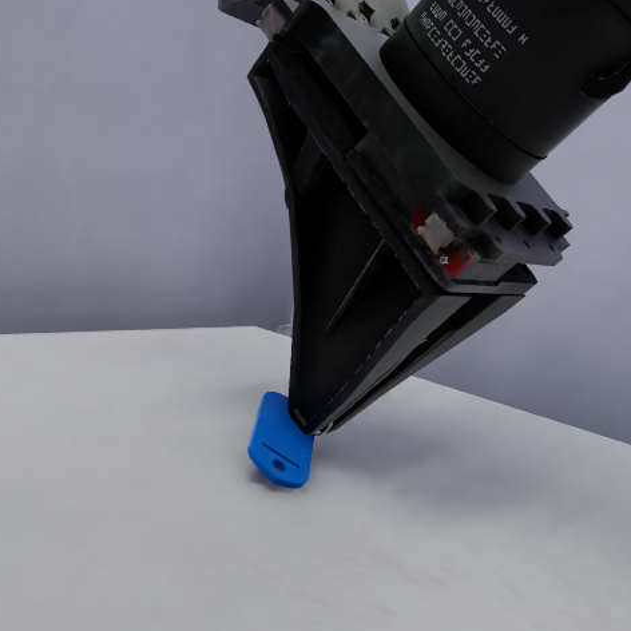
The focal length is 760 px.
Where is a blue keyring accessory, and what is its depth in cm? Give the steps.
Pixel: (278, 431)
Edge pixels: (252, 427), (311, 453)
Size in the image = √((311 - 252)² + (453 - 427)²) = 64 px
True size ≈ 2.3 cm
Distance = focal length · true size / size in the image = 760 · 2.3 / 64 = 27.3 cm
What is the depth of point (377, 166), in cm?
21.1
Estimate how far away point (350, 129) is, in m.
0.218
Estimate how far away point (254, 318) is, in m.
0.559
